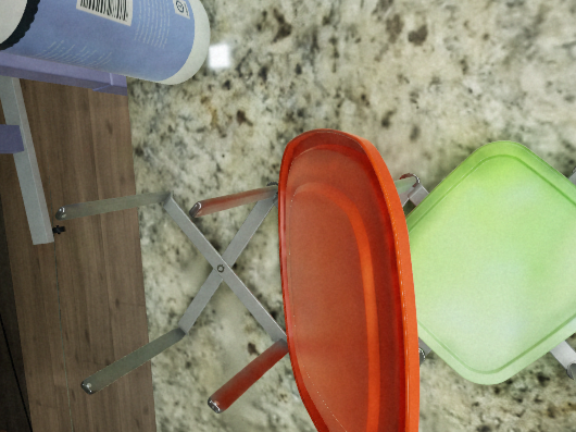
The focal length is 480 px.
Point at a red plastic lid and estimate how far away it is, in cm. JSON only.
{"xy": [318, 194], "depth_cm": 21.8}
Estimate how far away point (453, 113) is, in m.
0.263
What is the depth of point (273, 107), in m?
0.305
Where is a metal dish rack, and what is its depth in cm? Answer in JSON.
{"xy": [212, 205], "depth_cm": 23.0}
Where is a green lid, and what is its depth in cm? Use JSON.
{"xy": [526, 232], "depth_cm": 24.6}
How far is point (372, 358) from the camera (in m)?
0.181
